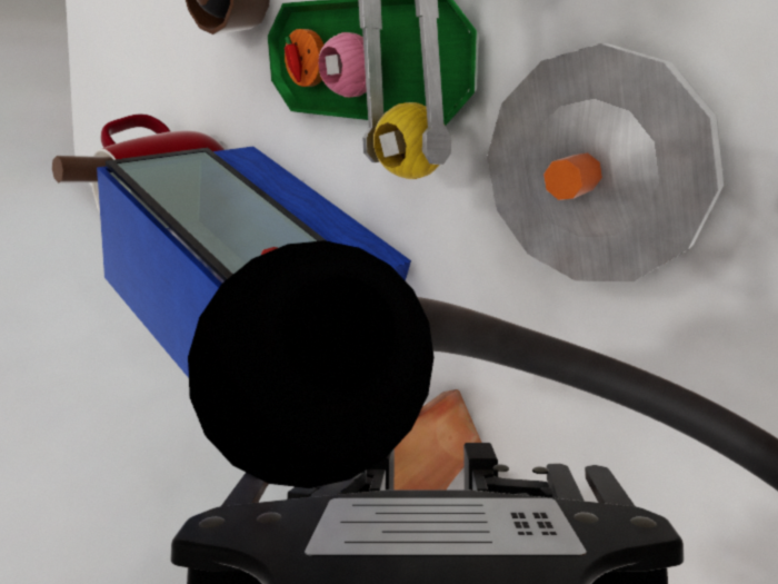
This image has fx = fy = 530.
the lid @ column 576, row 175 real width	10 cm
